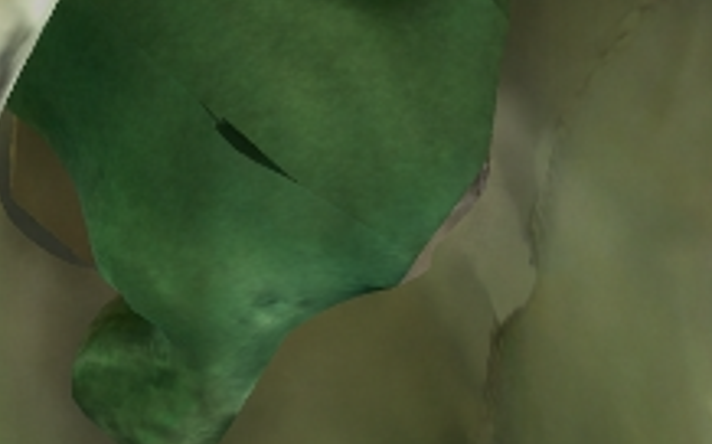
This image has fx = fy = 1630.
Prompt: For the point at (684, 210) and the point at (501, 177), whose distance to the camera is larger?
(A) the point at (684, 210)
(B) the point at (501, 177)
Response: B

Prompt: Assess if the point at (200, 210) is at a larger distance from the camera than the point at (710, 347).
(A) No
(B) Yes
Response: B

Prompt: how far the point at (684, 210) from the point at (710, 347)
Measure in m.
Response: 0.027 m

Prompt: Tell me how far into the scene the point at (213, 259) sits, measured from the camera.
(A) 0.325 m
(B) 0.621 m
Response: A

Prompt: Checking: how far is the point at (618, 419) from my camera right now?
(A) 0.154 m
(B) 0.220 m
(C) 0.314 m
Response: C

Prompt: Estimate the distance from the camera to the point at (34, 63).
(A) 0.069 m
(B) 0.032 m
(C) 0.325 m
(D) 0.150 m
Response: C

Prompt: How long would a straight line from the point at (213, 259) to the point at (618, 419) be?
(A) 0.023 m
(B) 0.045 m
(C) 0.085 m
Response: C

